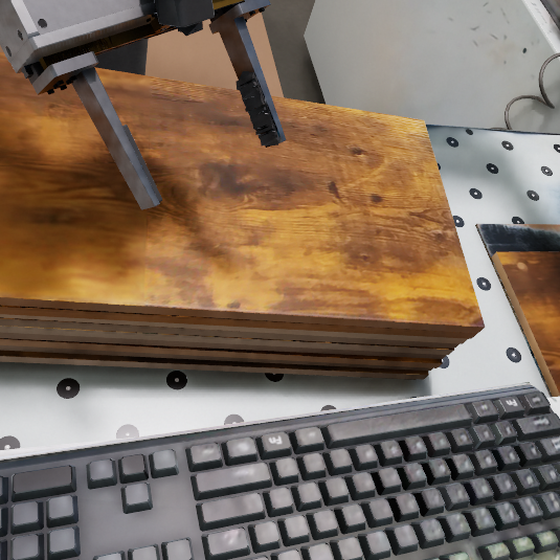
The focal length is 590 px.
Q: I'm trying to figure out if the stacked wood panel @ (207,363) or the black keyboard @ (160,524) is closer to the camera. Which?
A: The black keyboard.
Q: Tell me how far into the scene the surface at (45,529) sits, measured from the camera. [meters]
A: Approximately 0.326 m.
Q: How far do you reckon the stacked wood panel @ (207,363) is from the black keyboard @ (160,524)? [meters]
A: Approximately 0.224 m.
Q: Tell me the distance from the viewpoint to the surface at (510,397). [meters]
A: Approximately 0.448 m.
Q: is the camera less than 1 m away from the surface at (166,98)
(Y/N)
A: Y.
